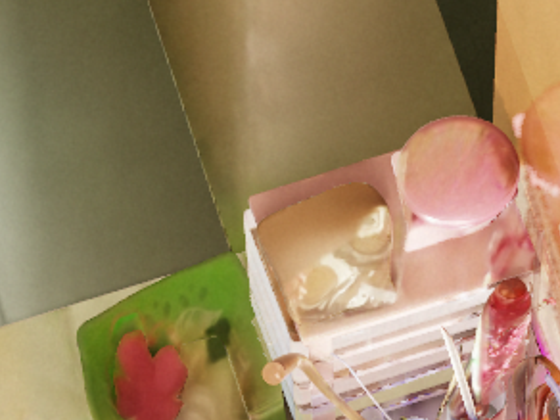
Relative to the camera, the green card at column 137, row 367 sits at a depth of 4.7m.
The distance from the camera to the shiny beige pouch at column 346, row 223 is 4.5m.
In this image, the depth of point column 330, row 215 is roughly 4.5m.
